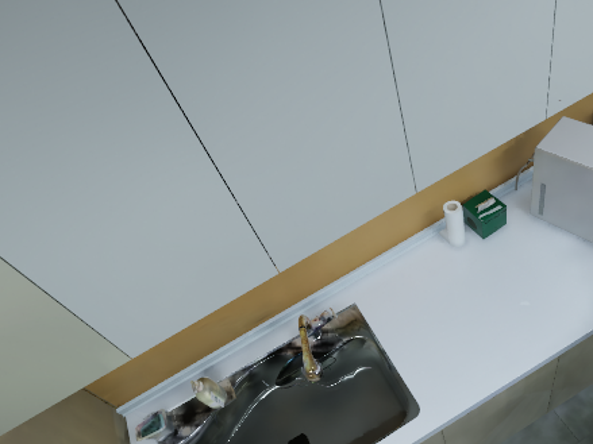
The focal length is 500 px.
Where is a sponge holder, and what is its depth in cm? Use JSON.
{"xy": [158, 436], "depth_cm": 174.8}
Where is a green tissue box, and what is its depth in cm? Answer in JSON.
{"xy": [482, 223], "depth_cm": 184.5}
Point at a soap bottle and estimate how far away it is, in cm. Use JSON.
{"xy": [208, 390], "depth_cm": 170.9}
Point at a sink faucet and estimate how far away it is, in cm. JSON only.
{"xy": [310, 366], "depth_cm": 151.9}
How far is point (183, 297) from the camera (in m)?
1.156
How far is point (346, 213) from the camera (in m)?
1.226
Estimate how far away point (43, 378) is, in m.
1.120
